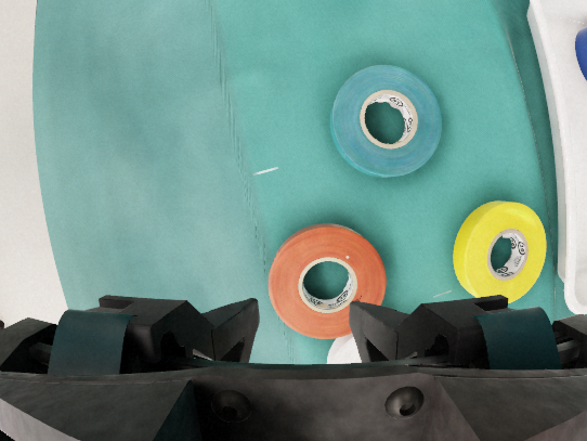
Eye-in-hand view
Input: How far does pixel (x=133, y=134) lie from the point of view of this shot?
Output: 0.242 metres.
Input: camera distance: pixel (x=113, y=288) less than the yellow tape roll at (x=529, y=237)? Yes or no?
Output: No.
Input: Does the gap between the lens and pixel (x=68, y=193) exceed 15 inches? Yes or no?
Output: No.
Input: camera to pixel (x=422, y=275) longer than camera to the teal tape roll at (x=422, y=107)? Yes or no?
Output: Yes.
